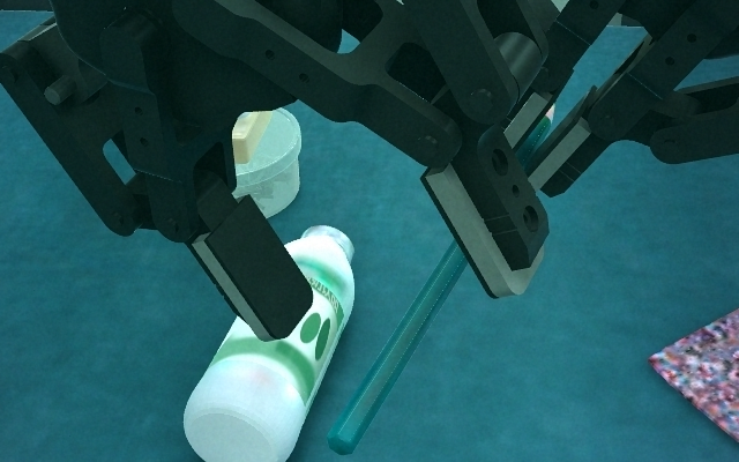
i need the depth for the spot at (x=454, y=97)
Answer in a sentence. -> Measured from the camera, the spot at (x=454, y=97) is 23.2 cm away.
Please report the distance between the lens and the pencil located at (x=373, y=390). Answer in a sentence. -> Along the camera's viewing axis, the pencil located at (x=373, y=390) is 27.0 cm out.
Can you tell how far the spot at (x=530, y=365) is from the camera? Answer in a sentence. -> In camera coordinates, the spot at (x=530, y=365) has a depth of 41.6 cm.
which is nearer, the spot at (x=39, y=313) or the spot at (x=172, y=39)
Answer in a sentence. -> Looking at the spot at (x=39, y=313) and the spot at (x=172, y=39), what sits nearer the lens is the spot at (x=172, y=39).
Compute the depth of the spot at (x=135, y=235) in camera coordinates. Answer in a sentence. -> The spot at (x=135, y=235) lies at roughly 49.2 cm from the camera.
